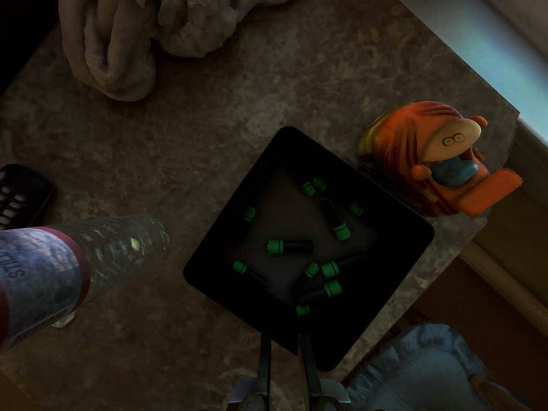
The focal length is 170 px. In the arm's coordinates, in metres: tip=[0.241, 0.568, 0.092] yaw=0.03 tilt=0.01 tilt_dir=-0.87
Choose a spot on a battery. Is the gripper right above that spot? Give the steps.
Battery: pixel (302, 246)
Going straight down, the gripper lands at: (279, 283)
Gap right in the picture ≈ 0.023 m
Gap up in the picture ≈ 0.048 m
Picture right, in the arm's axes = (cos(yaw), sin(yaw)) = (cos(0.03), sin(0.03)) = (1.000, 0.030)
Picture up, in the arm's axes = (-sin(yaw), cos(yaw)) = (-0.030, 1.000)
Move = gap right × picture right + gap up × picture up = 0.023 × (1.000, 0.030) + 0.048 × (-0.030, 1.000) = (0.022, 0.049) m
Target = tip + move = (0.241, 0.568) + (0.022, 0.049) = (0.263, 0.617) m
Length of the move = √(0.022² + 0.049²) = 0.054 m
Lined up (within 0.02 m)? 0.054 ≥ 0.02, so no
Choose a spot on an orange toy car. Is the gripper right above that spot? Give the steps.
Orange toy car: pixel (434, 154)
Going straight down, the gripper lands at: (279, 283)
Gap right in the picture ≈ 0.122 m
Gap up in the picture ≈ 0.136 m
Picture right, in the arm's axes = (cos(yaw), sin(yaw)) = (cos(0.03), sin(0.03)) = (1.000, 0.030)
Picture up, in the arm's axes = (-sin(yaw), cos(yaw)) = (-0.030, 1.000)
Move = gap right × picture right + gap up × picture up = 0.122 × (1.000, 0.030) + 0.136 × (-0.030, 1.000) = (0.118, 0.140) m
Target = tip + move = (0.241, 0.568) + (0.118, 0.140) = (0.359, 0.708) m
Length of the move = √(0.118² + 0.140²) = 0.183 m
Lined up (within 0.02 m)? 0.183 ≥ 0.02, so no
